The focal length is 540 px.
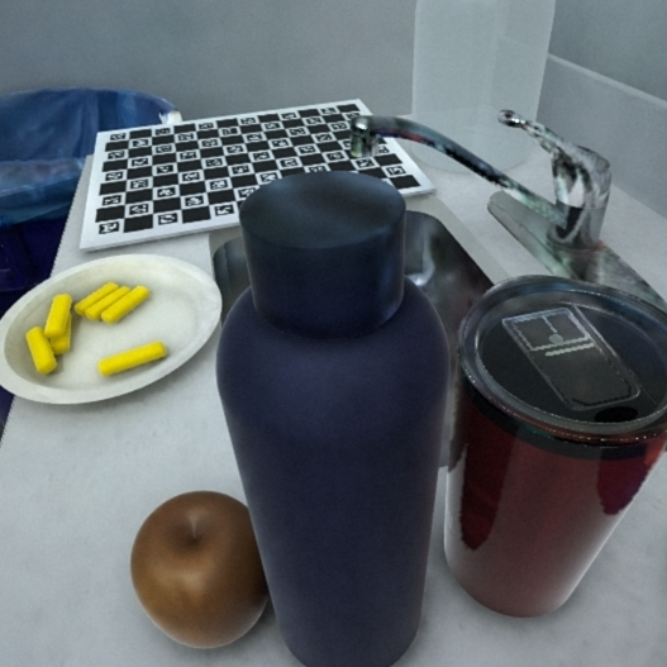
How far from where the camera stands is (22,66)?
3.963 feet

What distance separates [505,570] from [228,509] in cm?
12.9

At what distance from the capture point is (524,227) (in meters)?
0.526

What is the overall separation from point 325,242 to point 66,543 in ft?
0.920

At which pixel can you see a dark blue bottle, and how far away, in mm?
[348, 551], 176 mm

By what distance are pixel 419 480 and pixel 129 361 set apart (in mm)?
309

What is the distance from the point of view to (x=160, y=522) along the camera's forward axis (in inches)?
10.08

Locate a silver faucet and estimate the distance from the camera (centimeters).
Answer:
(571, 228), 47.6 centimeters

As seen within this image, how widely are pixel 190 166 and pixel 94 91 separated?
674 mm

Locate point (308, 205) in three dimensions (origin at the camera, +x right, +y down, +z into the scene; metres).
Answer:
(-0.006, -0.032, 0.137)

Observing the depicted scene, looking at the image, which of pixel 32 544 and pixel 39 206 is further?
pixel 39 206

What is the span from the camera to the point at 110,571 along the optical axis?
0.300 m

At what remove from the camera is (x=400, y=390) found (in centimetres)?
14.1

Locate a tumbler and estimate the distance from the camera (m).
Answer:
[537,496], 0.196 m

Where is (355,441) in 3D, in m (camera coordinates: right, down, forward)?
(0.006, 0.028, 0.142)

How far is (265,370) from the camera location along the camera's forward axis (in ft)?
0.465

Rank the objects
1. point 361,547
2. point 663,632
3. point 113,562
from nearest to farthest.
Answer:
point 361,547 < point 663,632 < point 113,562

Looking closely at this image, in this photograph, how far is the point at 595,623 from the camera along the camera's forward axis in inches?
10.34

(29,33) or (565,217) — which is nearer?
(565,217)

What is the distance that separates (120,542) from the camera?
313 millimetres
